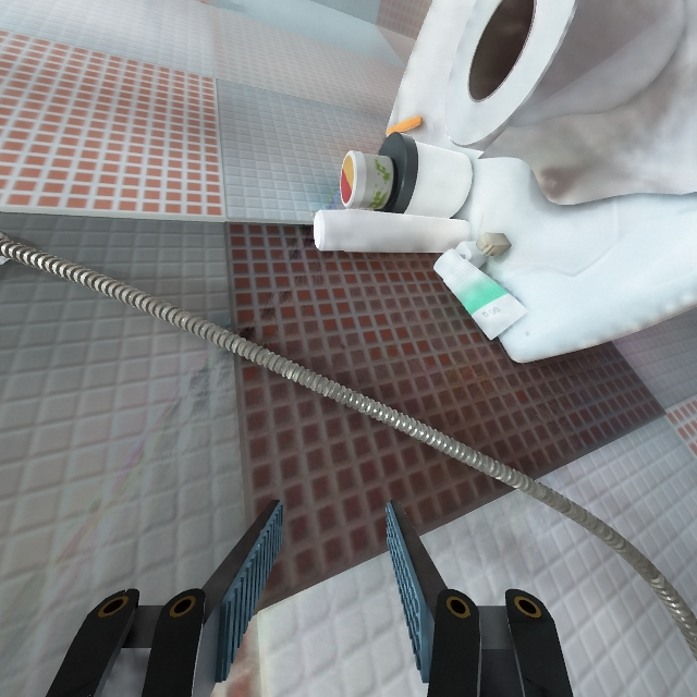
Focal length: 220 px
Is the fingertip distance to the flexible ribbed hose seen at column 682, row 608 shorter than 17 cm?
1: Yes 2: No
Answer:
2: No
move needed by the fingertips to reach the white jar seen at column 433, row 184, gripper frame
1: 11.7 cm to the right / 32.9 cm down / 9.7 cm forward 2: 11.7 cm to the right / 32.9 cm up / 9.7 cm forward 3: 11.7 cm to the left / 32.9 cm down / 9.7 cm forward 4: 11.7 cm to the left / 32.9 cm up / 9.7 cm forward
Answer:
2: 11.7 cm to the right / 32.9 cm up / 9.7 cm forward
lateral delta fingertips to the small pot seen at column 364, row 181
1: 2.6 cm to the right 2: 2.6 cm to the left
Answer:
1: 2.6 cm to the right
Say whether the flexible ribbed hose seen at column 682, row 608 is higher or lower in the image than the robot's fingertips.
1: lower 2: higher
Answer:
1: lower
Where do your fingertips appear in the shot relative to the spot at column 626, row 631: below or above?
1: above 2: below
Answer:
1: above
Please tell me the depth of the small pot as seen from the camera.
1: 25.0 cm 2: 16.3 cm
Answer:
1: 25.0 cm
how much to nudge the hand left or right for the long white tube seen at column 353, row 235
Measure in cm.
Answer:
1.4 cm to the right
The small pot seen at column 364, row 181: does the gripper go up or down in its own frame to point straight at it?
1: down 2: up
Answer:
2: up
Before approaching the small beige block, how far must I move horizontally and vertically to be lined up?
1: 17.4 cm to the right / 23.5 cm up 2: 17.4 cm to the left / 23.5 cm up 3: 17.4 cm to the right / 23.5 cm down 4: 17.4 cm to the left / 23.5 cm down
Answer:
1: 17.4 cm to the right / 23.5 cm up
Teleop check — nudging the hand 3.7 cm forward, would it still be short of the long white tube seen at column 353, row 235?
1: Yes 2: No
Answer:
1: Yes
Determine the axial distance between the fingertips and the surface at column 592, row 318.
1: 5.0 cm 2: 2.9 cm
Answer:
1: 5.0 cm
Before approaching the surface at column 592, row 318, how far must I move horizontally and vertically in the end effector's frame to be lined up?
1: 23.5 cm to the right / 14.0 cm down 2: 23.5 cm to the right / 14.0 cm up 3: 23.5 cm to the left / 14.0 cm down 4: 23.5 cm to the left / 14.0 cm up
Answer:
2: 23.5 cm to the right / 14.0 cm up
